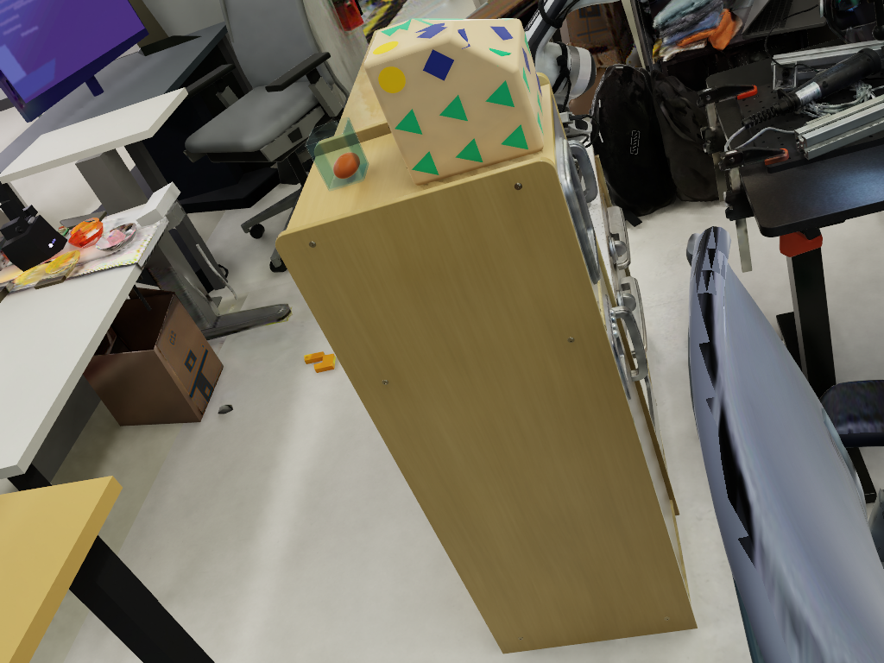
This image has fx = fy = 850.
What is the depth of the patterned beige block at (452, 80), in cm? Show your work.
Actual span ≈ 19.3 cm
Opposite edges: (435, 18), (478, 169)
Span in pixels = √((478 − 435)² + (169 − 18)²) = 157 px
Depth = focal length × actual span / span in pixels = 850 × 19.3 / 157 = 104.5 cm
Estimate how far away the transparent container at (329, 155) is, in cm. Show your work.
Actual span ≈ 9.8 cm
Opposite edges: (324, 124), (350, 185)
Span in pixels = √((350 − 324)² + (185 − 124)²) = 66 px
Depth = focal length × actual span / span in pixels = 850 × 9.8 / 66 = 126.2 cm
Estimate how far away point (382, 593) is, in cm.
194.0
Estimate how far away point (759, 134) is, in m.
1.423
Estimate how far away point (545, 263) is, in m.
1.127
